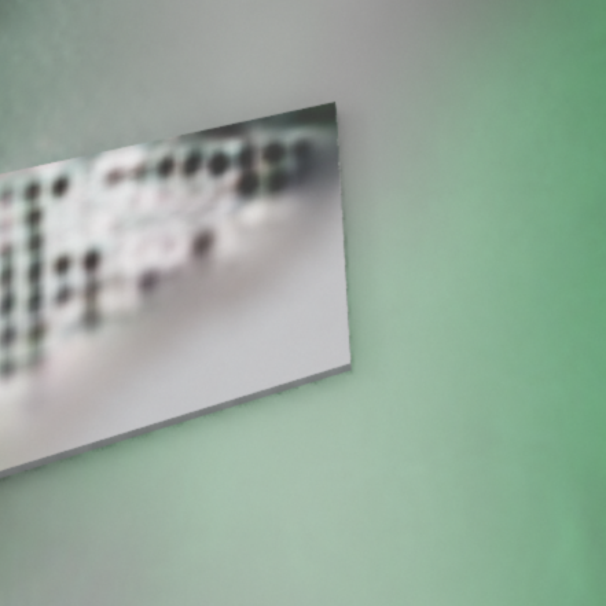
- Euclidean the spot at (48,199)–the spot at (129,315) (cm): 5.5
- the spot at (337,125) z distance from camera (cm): 80.4
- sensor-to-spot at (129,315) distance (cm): 76.2
